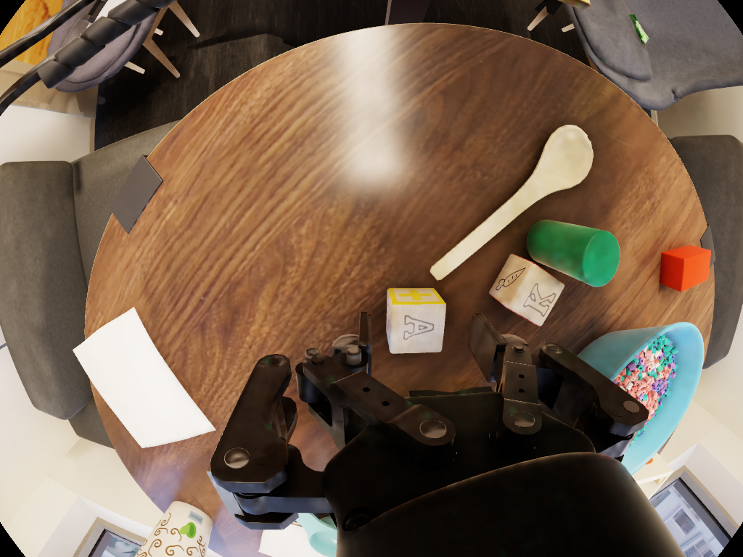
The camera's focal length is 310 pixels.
How far should the end effector advance along its axis to be level with the cream spoon at pixel 569,156? Reply in plain English.
19 mm forward.
Must the end effector translate rightward to align with the cream spoon at pixel 569,156? Write 1 for yes and 0 for no.
1
In the approach direction, what's the distance between the fingertips and the white napkin at pixel 146,396? Reply in plain English.
Something like 13 mm.
Please give the three-axis offset from the jaws to the spot at pixel 564,134. Reply in plain English.
The spot at pixel 564,134 is 99 mm right, 121 mm up and 15 mm forward.
How far ahead of the fingertips is the spot at pixel 191,404, measured along the gripper's pointing direction? Reply in plain English.
Around 14 mm to go.
How far forward along the approach axis does the spot at pixel 170,410 sit relative to the gripper's fingertips? Reply in plain English.
About 13 mm along the axis.
Q: lateral offset of the white napkin at pixel 146,396 from the end effector's fingertips. Reply in plain English.
Best guess: 221 mm left.
